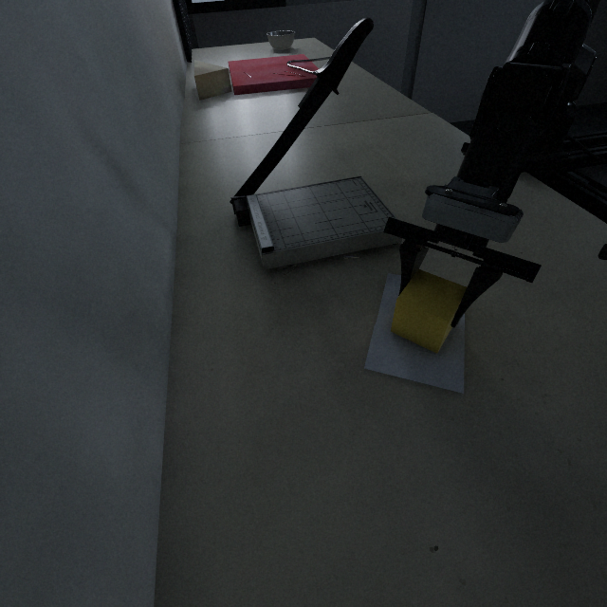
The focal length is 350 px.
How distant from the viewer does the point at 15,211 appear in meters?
0.236

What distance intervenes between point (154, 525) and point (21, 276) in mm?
219

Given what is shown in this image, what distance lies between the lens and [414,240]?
401mm

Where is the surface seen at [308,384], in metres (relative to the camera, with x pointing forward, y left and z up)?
(0.384, -0.006, -0.089)

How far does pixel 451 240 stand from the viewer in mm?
350

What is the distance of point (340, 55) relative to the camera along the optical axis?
0.507 metres

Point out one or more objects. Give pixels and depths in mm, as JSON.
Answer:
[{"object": "yellow cube", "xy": [427, 313], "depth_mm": 372}, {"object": "grey paper cutter", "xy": [340, 210], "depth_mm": 572}, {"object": "beige block", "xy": [210, 78], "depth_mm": 1160}, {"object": "bowl", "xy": [286, 36], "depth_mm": 1679}, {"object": "white paper", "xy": [407, 363], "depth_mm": 395}]

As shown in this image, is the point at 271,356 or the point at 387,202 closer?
the point at 271,356

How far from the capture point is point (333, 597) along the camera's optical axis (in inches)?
10.10

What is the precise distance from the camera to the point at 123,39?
65.6 centimetres

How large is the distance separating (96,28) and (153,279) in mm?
395

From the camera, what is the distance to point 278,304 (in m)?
0.473

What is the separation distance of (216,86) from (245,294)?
1.030 meters

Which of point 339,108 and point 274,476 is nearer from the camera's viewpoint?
point 274,476

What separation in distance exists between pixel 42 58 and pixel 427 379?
0.498 meters

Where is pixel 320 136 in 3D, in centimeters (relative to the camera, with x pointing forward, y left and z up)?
(89.9, -4.3, 43.2)

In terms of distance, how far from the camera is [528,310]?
446 millimetres

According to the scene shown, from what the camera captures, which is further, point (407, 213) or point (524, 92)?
point (407, 213)
